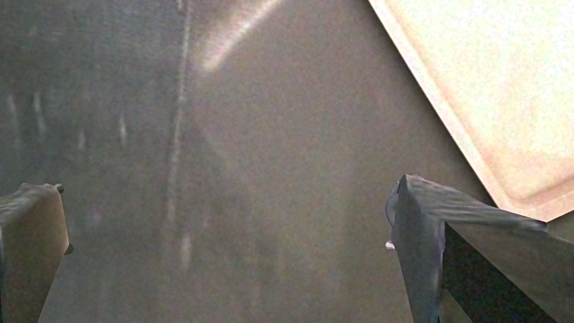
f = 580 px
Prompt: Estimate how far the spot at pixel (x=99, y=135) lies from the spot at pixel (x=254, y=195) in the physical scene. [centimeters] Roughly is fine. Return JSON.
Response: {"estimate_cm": 11}

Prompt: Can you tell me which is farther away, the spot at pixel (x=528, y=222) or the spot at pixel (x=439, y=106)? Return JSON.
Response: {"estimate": "spot at pixel (x=439, y=106)"}

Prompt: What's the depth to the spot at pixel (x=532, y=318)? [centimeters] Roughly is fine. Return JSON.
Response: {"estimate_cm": 6}

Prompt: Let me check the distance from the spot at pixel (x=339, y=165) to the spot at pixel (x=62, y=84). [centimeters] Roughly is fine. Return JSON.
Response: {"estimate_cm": 19}

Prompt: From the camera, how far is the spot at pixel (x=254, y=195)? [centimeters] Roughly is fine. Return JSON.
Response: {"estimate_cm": 37}

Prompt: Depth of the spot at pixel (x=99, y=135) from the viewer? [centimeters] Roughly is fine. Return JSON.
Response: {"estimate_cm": 37}

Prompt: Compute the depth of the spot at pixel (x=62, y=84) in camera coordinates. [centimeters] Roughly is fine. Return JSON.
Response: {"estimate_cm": 37}

